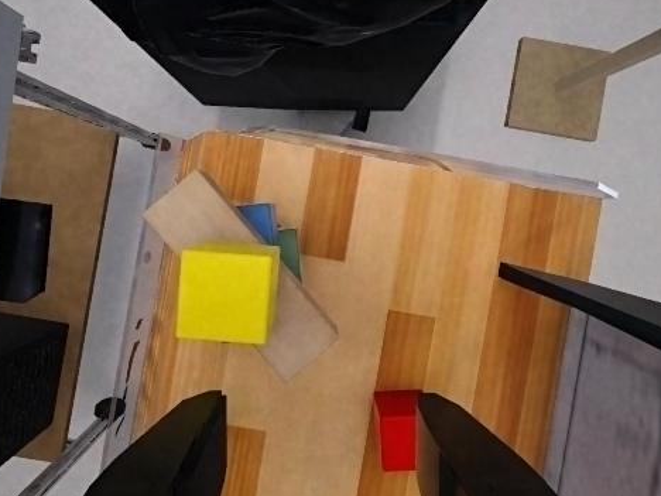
How far is pixel (x=263, y=452) beyond where the jaws currently end, along the gripper axis? Answer: approx. 11.8 centimeters
How much should the hand move up or down, in its own frame, to line up with the blue rectangular block at pixel (x=266, y=221)? Answer: up by 5.6 centimeters
Give the straight-line distance between the yellow block at pixel (x=239, y=284) and the tool tip. Answer: approx. 4.9 centimeters
If you want to line up with the blue rectangular block at pixel (x=266, y=221), is it a left or a right move? Answer: left
